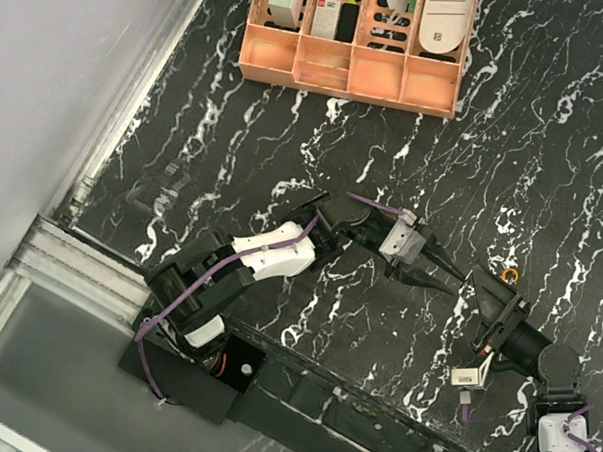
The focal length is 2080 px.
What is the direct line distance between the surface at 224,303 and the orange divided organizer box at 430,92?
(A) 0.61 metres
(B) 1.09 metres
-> A
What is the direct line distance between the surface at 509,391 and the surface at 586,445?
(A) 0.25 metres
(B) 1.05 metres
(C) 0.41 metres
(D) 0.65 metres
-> C
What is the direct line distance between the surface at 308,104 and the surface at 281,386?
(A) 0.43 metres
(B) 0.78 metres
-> A
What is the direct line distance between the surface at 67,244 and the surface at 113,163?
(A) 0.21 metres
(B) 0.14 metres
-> B
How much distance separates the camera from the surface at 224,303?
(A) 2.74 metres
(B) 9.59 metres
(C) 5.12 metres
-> A
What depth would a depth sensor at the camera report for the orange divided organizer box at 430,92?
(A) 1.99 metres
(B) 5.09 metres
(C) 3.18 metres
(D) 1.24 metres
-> C
